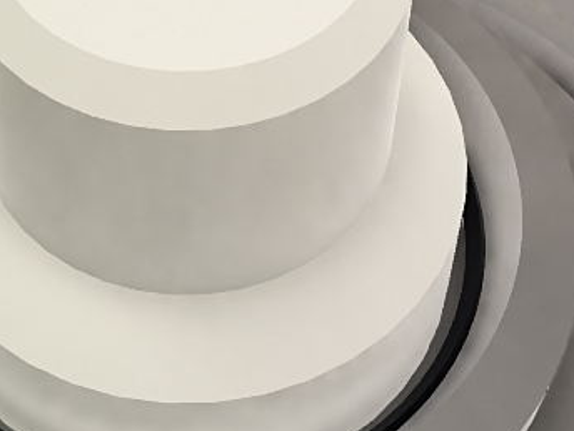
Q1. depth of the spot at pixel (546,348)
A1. 54 mm

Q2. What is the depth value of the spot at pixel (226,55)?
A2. 41 mm

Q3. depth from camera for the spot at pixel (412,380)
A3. 56 mm

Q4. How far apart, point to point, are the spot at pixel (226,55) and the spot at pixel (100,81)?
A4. 4 mm

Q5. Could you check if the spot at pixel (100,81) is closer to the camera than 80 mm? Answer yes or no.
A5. yes

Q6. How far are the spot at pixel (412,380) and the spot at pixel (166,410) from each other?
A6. 12 mm

